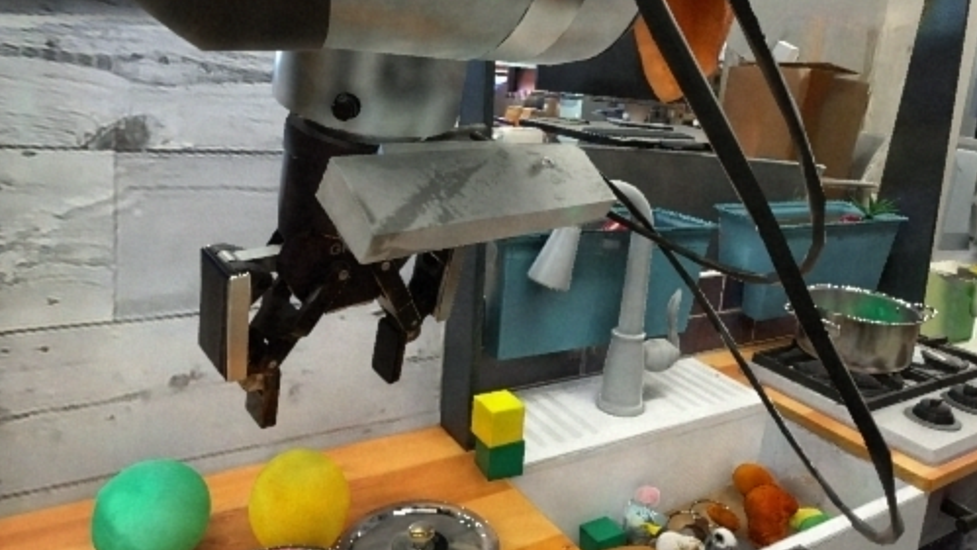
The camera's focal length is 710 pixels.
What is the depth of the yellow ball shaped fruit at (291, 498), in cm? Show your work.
Real size ≈ 5.6 cm
Edge pixels: (251, 498), (349, 498)
Size in the image = 349 - 251 = 98 px
Distance = focal length × real size / size in the image = 710 × 5.6 / 98 = 40.6 cm
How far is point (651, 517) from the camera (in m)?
0.615
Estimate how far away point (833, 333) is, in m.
0.727
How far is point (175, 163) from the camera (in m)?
0.461
